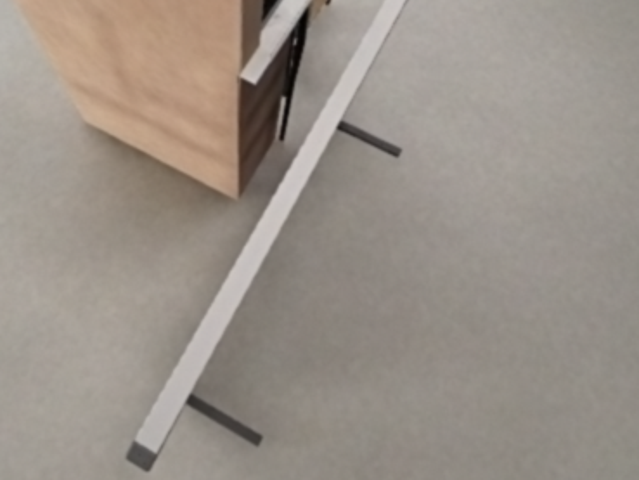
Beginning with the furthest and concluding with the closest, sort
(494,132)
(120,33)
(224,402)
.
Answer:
(494,132) > (224,402) > (120,33)

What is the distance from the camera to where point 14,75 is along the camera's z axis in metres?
1.523

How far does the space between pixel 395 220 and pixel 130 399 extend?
0.982 m

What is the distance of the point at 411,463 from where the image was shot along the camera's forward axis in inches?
55.29

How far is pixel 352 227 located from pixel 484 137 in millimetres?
597

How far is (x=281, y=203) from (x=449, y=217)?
1.185 metres

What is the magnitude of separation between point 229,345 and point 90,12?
37.43 inches

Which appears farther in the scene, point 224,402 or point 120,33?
point 224,402

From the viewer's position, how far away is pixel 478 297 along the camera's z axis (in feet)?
5.180

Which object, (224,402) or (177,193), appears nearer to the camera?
(224,402)

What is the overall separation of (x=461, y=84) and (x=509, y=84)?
0.182 m

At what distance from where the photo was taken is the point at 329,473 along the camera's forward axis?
135.8 centimetres

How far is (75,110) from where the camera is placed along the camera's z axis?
60.05 inches

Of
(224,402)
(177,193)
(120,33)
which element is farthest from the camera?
(177,193)

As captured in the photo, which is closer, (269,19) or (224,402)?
(269,19)

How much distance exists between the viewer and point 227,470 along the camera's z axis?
1.311m

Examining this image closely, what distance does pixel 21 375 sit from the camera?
1275 millimetres

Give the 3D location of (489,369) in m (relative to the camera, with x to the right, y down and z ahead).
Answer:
(0.488, 0.380, 1.519)

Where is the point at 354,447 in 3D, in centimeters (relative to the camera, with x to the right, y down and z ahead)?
(8.5, 57.7, 138.8)

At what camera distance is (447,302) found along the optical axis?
5.107 feet

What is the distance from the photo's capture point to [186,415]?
1.329 metres

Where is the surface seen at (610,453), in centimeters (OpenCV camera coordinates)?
(80.4, 59.5, 151.1)

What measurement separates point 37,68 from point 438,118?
1454mm
